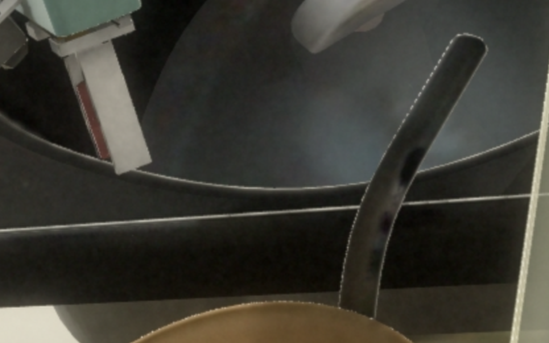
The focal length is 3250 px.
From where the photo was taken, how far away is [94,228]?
1.66 meters

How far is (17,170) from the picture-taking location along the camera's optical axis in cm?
174.6

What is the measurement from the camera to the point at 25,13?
1584mm

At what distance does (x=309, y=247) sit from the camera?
1.64m

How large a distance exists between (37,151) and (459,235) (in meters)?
0.26

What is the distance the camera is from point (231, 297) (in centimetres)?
175.5

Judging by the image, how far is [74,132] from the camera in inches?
76.17

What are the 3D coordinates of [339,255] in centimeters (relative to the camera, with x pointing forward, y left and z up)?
(164.0, -3.3, -4.2)

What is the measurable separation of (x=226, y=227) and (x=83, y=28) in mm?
176

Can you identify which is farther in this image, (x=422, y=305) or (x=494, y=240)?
(x=422, y=305)

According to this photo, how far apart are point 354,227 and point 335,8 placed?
408mm

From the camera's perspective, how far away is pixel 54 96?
1.93 metres

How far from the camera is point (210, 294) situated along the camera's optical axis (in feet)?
5.52

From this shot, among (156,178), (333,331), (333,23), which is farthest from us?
(333,23)

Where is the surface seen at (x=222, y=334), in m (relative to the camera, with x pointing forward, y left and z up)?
(1.620, 0.026, -0.081)

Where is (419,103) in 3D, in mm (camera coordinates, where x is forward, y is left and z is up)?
(1616, -72, 34)

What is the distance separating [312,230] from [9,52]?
18.2 centimetres

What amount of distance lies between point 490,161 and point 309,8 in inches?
14.42

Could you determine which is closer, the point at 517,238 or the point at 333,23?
the point at 517,238

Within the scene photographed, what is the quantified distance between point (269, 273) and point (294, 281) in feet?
0.04

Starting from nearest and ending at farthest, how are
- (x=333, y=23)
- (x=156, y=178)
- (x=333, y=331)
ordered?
(x=333, y=331) < (x=156, y=178) < (x=333, y=23)

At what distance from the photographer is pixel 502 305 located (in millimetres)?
1726
